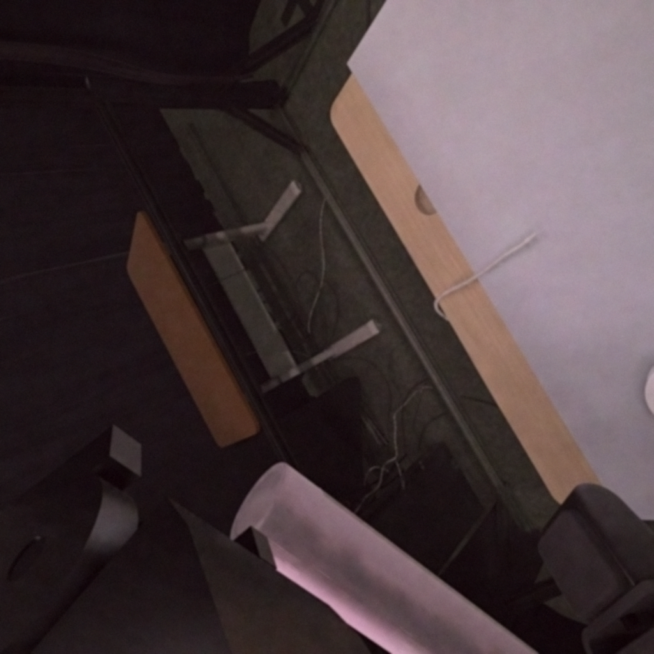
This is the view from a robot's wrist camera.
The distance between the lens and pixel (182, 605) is 19 mm.
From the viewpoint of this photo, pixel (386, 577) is 106 mm away.
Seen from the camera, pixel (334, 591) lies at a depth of 101 mm.
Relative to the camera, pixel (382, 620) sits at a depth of 104 mm.
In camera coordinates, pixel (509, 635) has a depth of 125 mm.
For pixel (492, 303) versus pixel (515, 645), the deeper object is pixel (492, 303).
